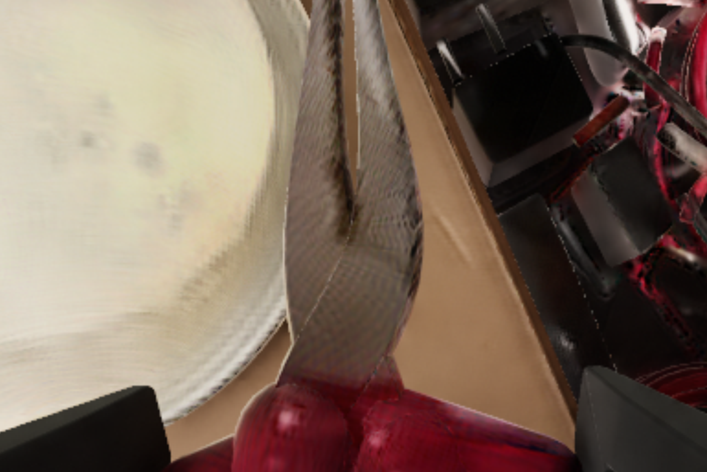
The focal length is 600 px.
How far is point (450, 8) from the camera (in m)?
0.220
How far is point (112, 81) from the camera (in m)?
0.097
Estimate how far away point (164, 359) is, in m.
0.123
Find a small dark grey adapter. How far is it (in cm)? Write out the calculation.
Location: (617, 217)
Edge pixels: (598, 156), (645, 251)
Size in pixels = √((645 − 598)² + (251 − 156)²) = 106 px
Real size ≈ 3.6 cm
Distance from the camera = focal length × real size / size in pixels = 600 × 3.6 / 106 = 20.4 cm
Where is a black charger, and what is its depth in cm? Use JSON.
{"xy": [522, 89], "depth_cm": 20.9}
